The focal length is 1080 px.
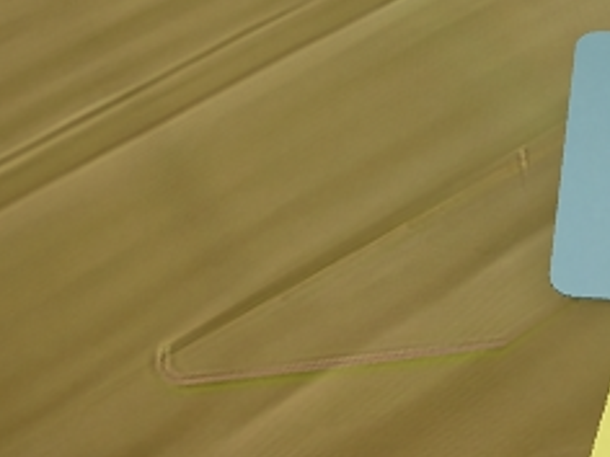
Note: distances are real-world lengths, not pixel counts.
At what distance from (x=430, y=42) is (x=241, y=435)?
0.112 m

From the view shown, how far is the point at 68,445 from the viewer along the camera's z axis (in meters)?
0.216

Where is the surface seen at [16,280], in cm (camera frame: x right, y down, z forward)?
(-6.2, 1.1, 24.6)

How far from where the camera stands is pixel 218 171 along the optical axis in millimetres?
254

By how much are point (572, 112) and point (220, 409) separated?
0.334 feet

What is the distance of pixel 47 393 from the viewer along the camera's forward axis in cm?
22.5

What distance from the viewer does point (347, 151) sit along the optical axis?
24.9 centimetres

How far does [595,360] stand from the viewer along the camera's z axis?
7.93 inches

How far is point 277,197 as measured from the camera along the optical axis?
0.803 ft

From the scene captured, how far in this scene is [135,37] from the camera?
29.1 centimetres

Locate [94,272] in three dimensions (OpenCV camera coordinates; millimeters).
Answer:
(-45, 9, 242)

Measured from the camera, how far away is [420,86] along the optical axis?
258mm

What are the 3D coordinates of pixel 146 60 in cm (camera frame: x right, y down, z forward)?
(-4.0, -4.3, 28.4)

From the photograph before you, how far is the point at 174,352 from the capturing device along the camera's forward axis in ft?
0.736
